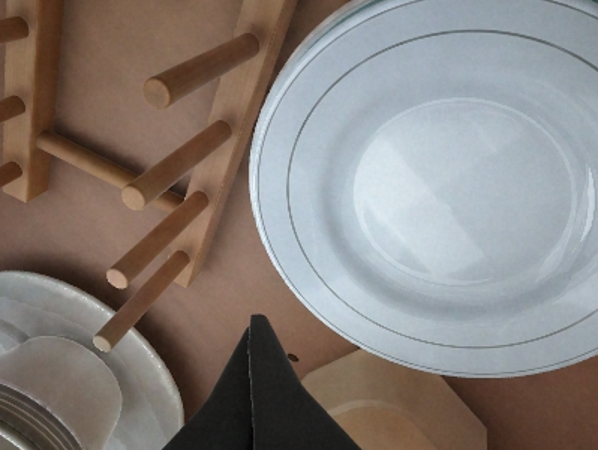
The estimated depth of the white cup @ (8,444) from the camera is 13.6 in.
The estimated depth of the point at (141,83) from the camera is 9.7 in.
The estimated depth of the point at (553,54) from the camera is 5.5 in.
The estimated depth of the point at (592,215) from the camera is 6.5 in.
